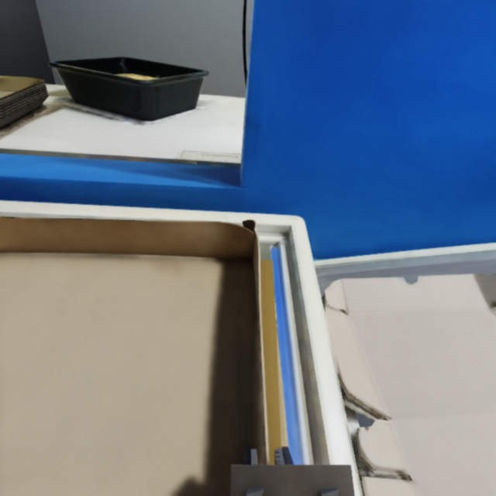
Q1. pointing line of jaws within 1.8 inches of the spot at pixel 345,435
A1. No

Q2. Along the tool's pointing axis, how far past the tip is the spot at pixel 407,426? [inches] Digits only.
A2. 8.2

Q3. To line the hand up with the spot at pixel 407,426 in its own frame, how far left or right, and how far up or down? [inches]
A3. 6.7 right / 2.8 down

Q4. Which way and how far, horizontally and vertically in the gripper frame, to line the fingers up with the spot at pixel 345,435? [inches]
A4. 3.4 right / 2.4 down

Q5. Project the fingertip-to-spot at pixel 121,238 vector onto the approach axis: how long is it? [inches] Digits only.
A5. 5.0

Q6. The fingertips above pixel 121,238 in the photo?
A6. No

